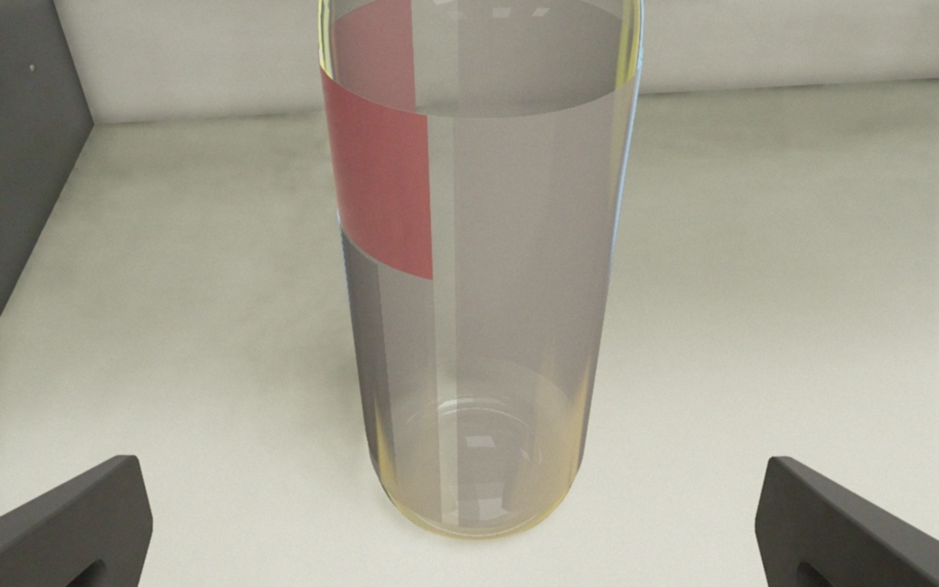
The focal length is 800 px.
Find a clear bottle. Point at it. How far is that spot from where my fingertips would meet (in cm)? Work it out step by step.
Where the fingertips would meet: pixel (453, 489), depth ≈ 11.6 cm
Clear bottle: pixel (525, 105), depth ≈ 11.6 cm
Forward = object depth - fingertip depth = 11.6 - 11.6 = 0.0 cm
Right of the fingertips ≈ 1.0 cm
Down from the fingertips ≈ -5.6 cm
Total distance = sqrt(forward^2 + right^2 + down^2) = sqrt(0.0^2 + 1.0^2 + (-5.6)^2) = 5.7 cm
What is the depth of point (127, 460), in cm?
10.9
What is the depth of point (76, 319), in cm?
25.8
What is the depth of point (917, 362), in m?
0.243
